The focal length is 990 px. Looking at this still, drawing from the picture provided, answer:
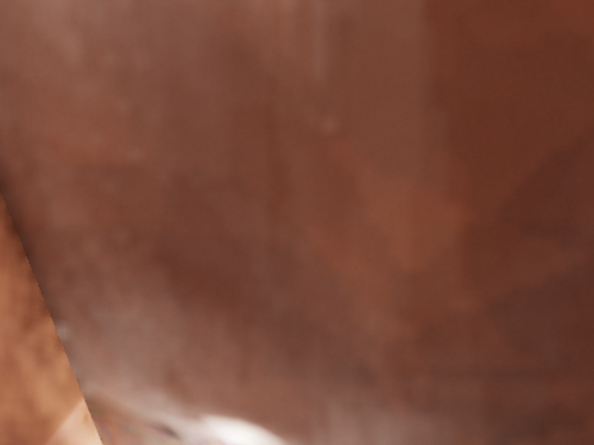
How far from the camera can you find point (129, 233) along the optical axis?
0.110m

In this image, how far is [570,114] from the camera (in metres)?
0.074

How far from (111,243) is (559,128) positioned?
0.185 feet

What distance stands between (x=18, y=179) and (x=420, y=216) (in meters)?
0.048

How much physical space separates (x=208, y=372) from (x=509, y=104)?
65 mm

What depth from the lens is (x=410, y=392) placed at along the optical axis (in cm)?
11.0

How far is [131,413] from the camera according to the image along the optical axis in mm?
146

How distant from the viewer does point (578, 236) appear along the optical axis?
8.2cm

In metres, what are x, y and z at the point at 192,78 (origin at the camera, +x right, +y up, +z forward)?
(-0.009, 0.013, 0.087)

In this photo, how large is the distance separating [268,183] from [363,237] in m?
0.010

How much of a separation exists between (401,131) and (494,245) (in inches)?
0.55

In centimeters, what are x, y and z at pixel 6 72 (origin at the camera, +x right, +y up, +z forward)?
(-2.8, 1.5, 9.7)

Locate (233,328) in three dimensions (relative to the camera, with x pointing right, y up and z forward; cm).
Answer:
(-0.8, -1.3, 11.6)

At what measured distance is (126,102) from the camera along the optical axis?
9.3 cm

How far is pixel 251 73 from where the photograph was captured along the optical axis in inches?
3.31

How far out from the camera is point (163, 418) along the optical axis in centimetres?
14.2

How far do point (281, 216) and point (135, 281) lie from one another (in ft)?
0.092

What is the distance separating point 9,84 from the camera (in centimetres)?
9.8
